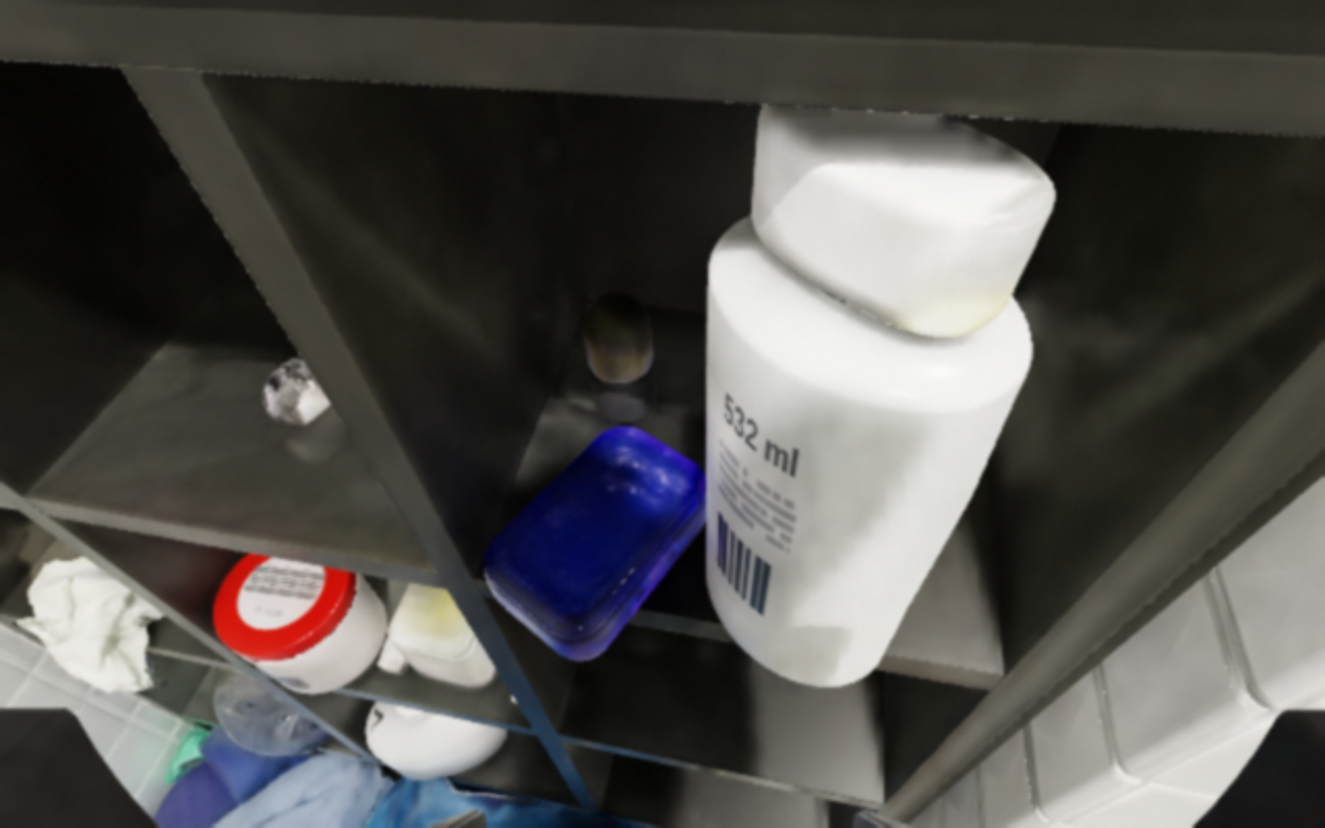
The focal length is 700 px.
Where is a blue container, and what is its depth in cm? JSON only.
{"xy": [566, 574], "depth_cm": 29.3}
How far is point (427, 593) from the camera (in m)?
0.520
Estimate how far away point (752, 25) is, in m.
0.119
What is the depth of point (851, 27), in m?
0.116
